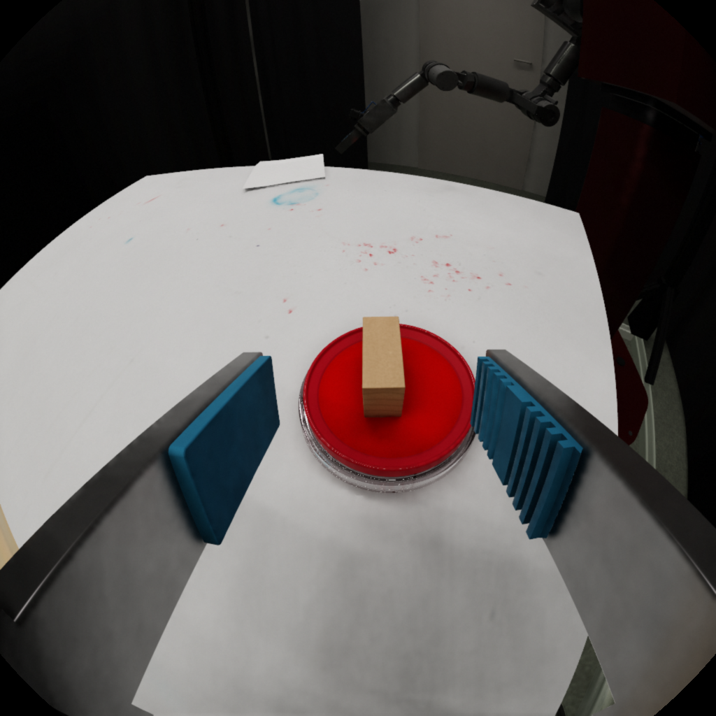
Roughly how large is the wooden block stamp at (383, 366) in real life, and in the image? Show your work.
Physical size ~ 4.0 cm
Opposite edges: (383, 316), (383, 417)
Apparent size = 417 - 316 = 101 px
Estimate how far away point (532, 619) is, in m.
0.079
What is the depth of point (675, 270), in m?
0.760
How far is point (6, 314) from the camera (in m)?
0.246
